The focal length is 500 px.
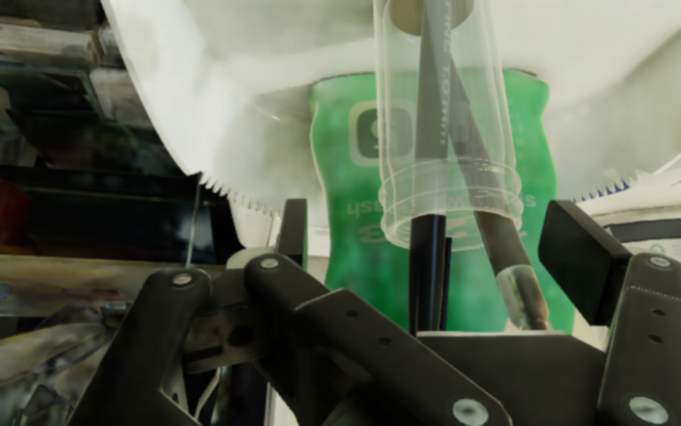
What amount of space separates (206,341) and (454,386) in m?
0.057

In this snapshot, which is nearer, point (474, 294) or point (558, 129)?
point (474, 294)

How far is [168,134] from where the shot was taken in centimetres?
22.4

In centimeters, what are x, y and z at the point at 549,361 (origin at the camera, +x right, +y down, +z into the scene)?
(3.7, 2.6, 9.0)

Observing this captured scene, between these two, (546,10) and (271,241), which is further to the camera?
(271,241)

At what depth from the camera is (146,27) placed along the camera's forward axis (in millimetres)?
192

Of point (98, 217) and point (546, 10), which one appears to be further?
point (98, 217)

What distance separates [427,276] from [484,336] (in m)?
0.068

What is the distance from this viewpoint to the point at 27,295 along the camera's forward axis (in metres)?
0.998

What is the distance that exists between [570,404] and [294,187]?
224mm

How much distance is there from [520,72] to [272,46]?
0.120 m

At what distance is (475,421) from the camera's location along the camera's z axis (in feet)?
0.222

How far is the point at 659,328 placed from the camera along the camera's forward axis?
3.44 inches

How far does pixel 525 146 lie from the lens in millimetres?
231

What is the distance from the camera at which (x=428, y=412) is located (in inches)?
2.74

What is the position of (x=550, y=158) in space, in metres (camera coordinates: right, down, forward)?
(0.097, -0.025, 0.233)

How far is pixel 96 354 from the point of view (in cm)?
92.3

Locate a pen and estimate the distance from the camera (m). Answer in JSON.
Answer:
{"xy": [527, 314], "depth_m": 0.133}
